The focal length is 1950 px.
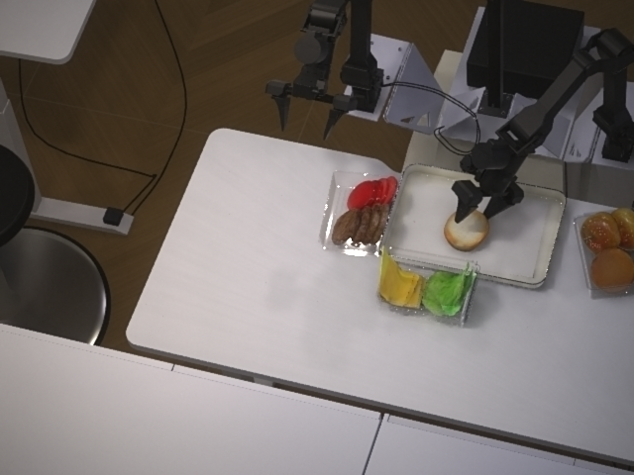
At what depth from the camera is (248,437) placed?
139.08 inches

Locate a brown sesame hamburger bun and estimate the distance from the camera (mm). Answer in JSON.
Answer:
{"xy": [598, 224], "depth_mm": 4164}

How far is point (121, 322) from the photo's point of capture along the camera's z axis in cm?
519.0

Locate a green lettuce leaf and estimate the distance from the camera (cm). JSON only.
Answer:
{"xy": [455, 289], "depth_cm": 411.5}

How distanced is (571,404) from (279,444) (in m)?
0.761

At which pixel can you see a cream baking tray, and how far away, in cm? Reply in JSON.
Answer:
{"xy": [555, 204], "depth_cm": 428.7}

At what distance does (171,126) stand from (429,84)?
1097mm

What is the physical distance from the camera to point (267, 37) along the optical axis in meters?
5.719

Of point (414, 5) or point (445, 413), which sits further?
point (414, 5)

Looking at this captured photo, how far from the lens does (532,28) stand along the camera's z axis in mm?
4751

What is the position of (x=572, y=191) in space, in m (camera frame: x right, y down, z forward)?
(0.632, -0.114, 4.839)

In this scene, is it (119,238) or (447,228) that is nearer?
(447,228)

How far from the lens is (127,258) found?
530.6cm

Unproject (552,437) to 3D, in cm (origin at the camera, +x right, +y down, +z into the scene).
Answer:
(47.7, 40.7, 396.2)

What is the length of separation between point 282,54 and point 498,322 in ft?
5.806

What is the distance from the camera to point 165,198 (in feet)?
17.756

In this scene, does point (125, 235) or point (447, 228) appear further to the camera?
point (125, 235)

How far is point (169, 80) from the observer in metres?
5.652

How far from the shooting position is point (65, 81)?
5.680m

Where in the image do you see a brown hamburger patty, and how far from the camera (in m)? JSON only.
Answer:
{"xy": [374, 224], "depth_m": 4.192}

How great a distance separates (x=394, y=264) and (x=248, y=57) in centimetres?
167.2
